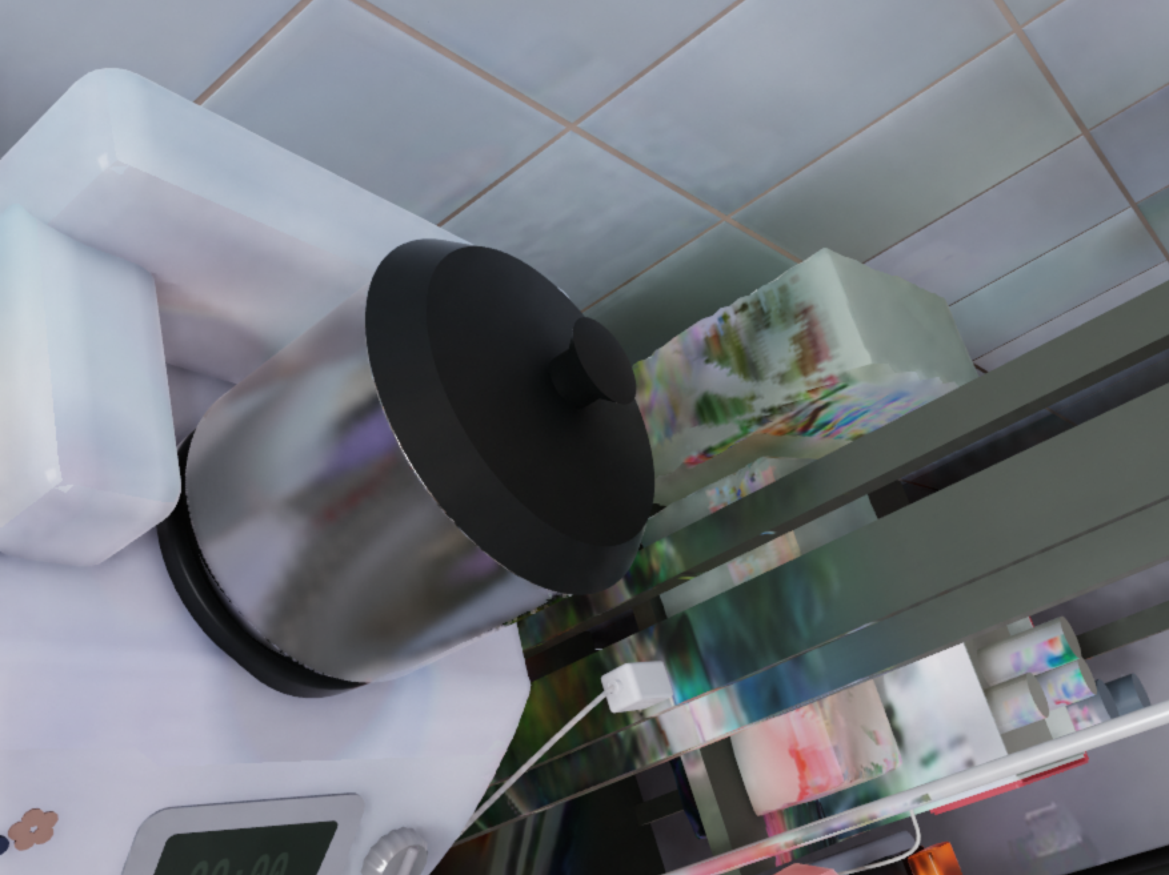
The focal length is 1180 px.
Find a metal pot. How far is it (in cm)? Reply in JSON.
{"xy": [275, 525], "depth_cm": 47.2}
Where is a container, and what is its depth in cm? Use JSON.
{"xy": [545, 485], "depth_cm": 46.1}
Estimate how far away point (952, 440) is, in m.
0.765
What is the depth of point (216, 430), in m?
0.499
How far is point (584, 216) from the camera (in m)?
0.868
